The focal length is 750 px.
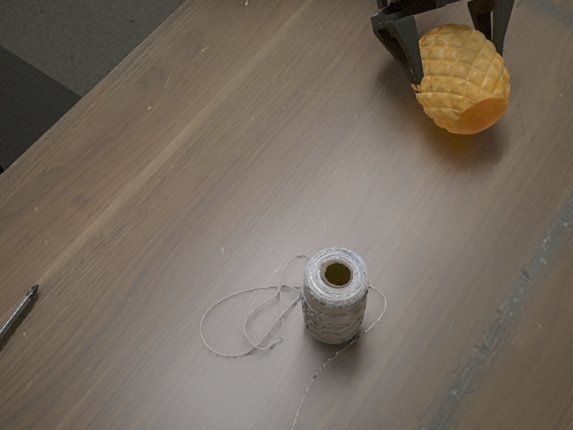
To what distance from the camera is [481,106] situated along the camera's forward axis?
67.4 cm

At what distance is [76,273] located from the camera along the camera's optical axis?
691 millimetres

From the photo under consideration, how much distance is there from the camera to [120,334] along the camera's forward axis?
2.176ft

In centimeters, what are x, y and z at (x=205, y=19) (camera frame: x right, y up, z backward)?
(-8.8, 21.3, -82.6)

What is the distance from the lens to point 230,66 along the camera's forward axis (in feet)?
2.611

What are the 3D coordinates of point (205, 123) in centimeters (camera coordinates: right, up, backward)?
(-8.2, 9.2, -76.3)

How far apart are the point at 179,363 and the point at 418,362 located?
0.672 feet

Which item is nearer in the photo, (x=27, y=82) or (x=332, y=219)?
(x=332, y=219)

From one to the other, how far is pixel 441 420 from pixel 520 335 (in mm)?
105

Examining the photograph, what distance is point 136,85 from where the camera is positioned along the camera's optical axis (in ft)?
2.581

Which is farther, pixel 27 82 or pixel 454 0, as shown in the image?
pixel 27 82

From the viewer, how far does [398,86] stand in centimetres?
78.0

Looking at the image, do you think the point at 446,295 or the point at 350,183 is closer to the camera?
the point at 446,295

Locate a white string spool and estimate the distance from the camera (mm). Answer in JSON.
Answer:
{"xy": [335, 293], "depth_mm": 568}

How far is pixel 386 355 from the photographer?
0.649 meters

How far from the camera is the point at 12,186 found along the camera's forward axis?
0.734m

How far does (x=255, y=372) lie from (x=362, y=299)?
0.126 metres

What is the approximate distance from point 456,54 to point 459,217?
0.151 m
